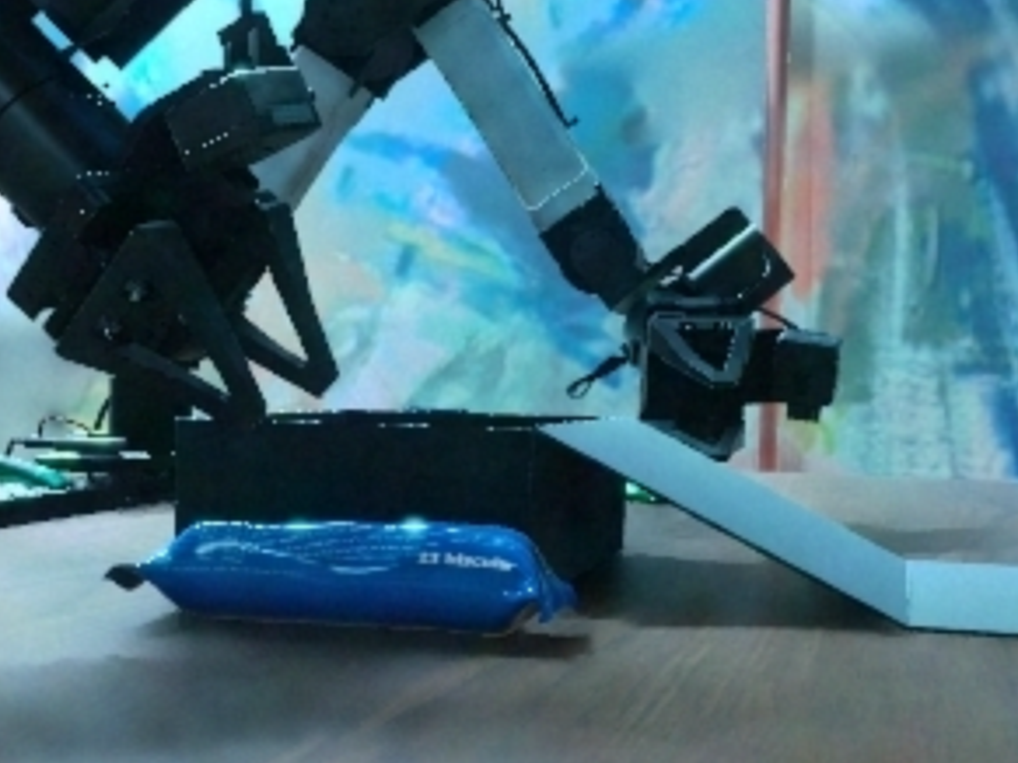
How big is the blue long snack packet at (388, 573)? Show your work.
True size ≈ 16.3 cm
Opposite edges: (150, 559), (569, 585)
Apparent size = √((569 − 150)² + (585 − 559)²) = 420 px
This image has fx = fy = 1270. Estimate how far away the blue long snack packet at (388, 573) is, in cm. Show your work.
Depth = focal length × true size ÷ apparent size = 1270 × 16.3 ÷ 420 = 49.3 cm
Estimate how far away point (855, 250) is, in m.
1.61
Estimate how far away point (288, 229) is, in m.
0.54
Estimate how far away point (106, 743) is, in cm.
34.6
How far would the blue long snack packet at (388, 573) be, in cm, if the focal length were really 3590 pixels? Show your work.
Depth = focal length × true size ÷ apparent size = 3590 × 16.3 ÷ 420 = 139.3 cm
